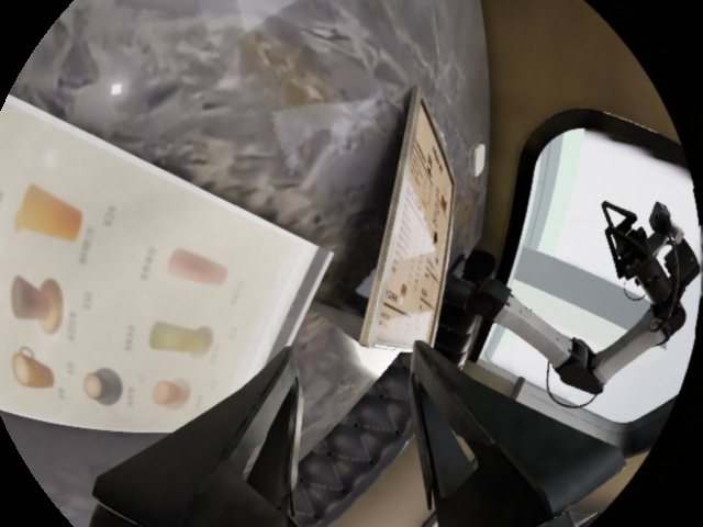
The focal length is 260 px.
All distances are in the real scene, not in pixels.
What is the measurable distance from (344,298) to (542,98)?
1.938ft

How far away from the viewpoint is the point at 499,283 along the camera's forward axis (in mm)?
522

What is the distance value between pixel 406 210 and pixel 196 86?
0.210 meters

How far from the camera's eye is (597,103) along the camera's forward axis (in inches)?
11.83

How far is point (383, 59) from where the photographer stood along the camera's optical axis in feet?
0.716

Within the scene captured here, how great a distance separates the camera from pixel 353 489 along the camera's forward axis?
78.5cm

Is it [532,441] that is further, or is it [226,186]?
[226,186]

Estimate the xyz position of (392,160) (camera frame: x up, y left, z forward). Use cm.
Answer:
(12.1, -4.8, 29.1)

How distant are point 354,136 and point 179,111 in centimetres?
16.1

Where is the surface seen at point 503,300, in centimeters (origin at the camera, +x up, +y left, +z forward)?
(-7.6, -31.6, 48.2)

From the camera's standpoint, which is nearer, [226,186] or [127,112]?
[127,112]

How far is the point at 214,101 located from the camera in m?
0.132

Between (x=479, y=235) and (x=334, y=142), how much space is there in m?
0.658

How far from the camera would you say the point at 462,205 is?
53.0 centimetres

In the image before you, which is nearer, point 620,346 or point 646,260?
point 646,260

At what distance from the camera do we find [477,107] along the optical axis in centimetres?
43.4

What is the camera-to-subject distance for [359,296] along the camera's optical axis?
13.45 inches

